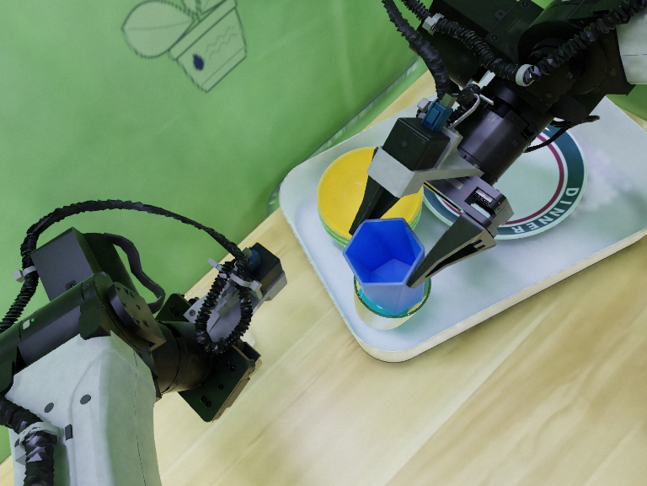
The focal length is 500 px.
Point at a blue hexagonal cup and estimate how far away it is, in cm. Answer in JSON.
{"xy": [393, 255], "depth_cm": 50.4}
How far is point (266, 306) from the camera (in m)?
0.626
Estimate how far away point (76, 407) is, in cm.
22.2
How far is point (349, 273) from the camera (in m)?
0.617
